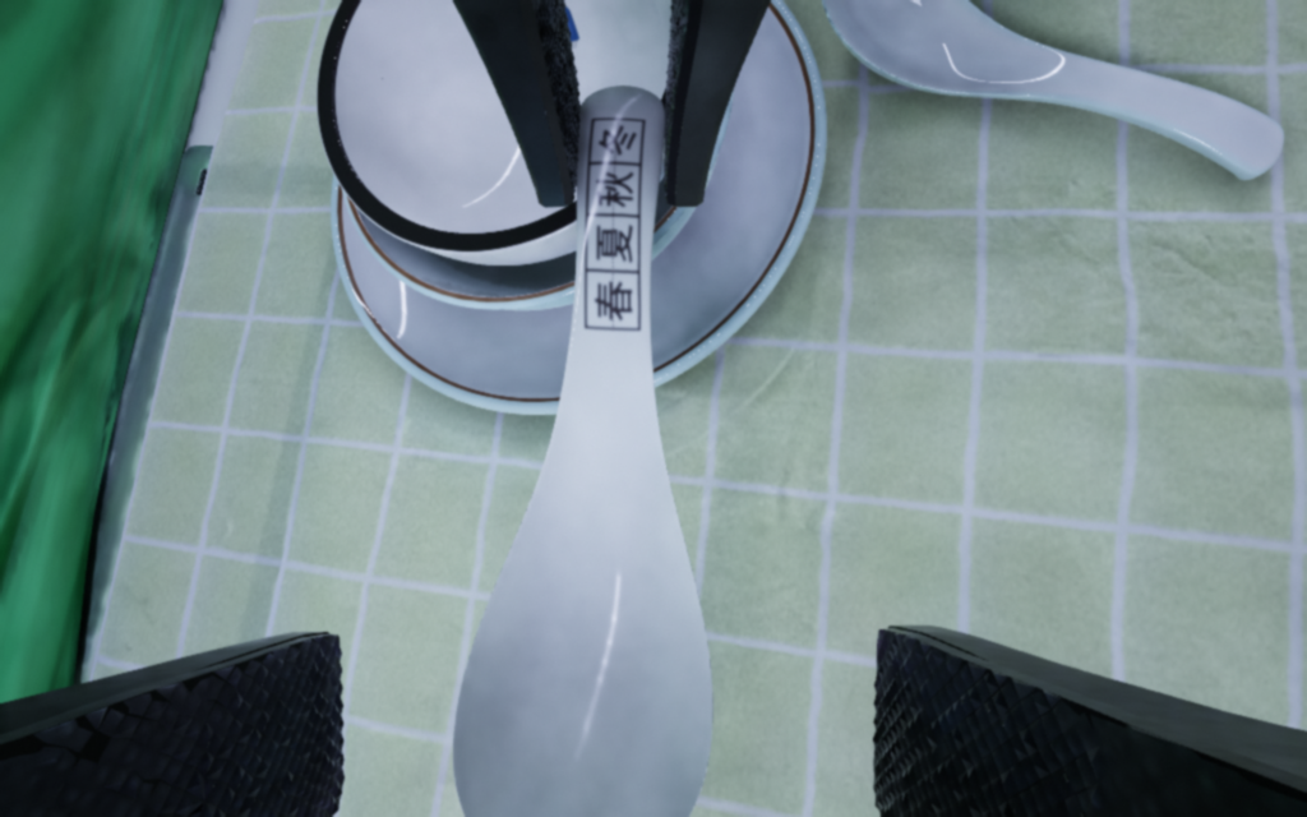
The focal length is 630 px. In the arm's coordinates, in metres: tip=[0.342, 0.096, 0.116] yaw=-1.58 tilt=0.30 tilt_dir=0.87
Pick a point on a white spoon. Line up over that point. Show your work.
White spoon: at (604, 594)
Going straight down, the gripper lands at: (660, 653)
Offset right in the picture ≈ -0.011 m
Offset up in the picture ≈ 0.009 m
Picture right, in the arm's axes = (cos(yaw), sin(yaw)) = (cos(-1.58), sin(-1.58)) = (-0.009, -1.000)
Picture up, in the arm's axes = (-sin(yaw), cos(yaw)) = (1.000, -0.009)
Move = offset right × picture right + offset up × picture up = -0.011 × (-0.009, -1.000) + 0.009 × (1.000, -0.009) = (0.009, 0.011) m
Goal = tip + move = (0.342, 0.096) + (0.009, 0.011) = (0.351, 0.107) m
Length of the move = √(0.009² + 0.011²) = 0.014 m
Already lined up (within 0.02 m)? 0.014 < 0.02, so yes
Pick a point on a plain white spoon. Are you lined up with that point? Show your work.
Plain white spoon: at (906, 45)
Going straight down, the gripper lands at: (660, 653)
Offset right in the picture ≈ 0.063 m
Offset up in the picture ≈ 0.179 m
Picture right, in the arm's axes = (cos(yaw), sin(yaw)) = (cos(-1.58), sin(-1.58)) = (-0.009, -1.000)
Picture up, in the arm's axes = (-sin(yaw), cos(yaw)) = (1.000, -0.009)
Move = offset right × picture right + offset up × picture up = 0.063 × (-0.009, -1.000) + 0.179 × (1.000, -0.009) = (0.178, -0.065) m
Goal = tip + move = (0.342, 0.096) + (0.178, -0.065) = (0.520, 0.031) m
Length of the move = √(0.178² + (-0.065)²) = 0.189 m
Lined up (within 0.02 m)? 0.189 ≥ 0.02, so no
